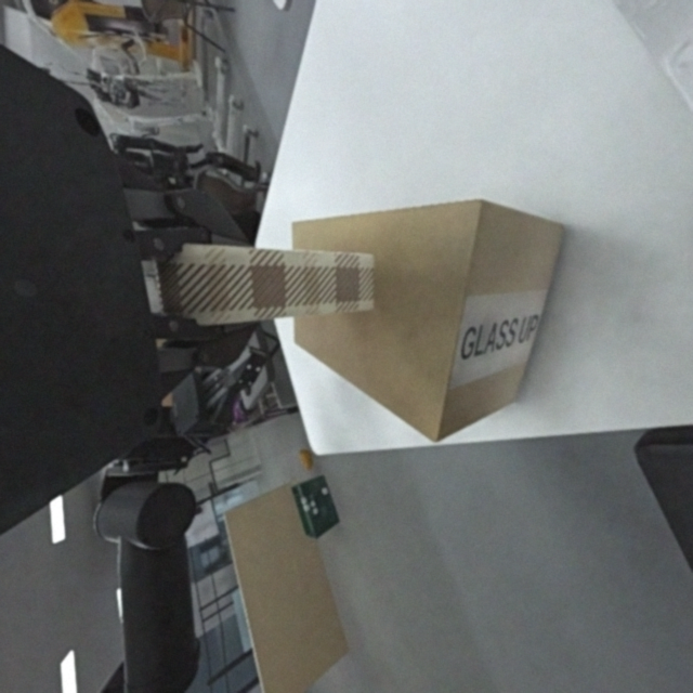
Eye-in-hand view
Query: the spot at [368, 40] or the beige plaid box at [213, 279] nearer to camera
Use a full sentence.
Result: Comparing how far the spot at [368, 40] and the beige plaid box at [213, 279] are from the camera, the nearer is the beige plaid box at [213, 279].
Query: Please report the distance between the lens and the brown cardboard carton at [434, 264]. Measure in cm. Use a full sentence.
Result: The brown cardboard carton at [434, 264] sits 15.3cm from the camera.
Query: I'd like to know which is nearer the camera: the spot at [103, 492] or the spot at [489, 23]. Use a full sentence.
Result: In this photo, of the spot at [103, 492] and the spot at [489, 23], the one closer to the camera is the spot at [489, 23].
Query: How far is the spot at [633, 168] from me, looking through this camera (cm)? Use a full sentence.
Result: From the viewpoint of this photo, the spot at [633, 168] is 15.4cm away.
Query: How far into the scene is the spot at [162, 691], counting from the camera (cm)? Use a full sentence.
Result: Along the camera's viewing axis, the spot at [162, 691] is 31.6cm out.
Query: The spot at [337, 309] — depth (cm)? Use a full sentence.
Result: From the viewpoint of this photo, the spot at [337, 309] is 14.4cm away.
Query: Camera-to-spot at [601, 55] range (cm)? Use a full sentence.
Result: The camera is separated from the spot at [601, 55] by 15.8cm.
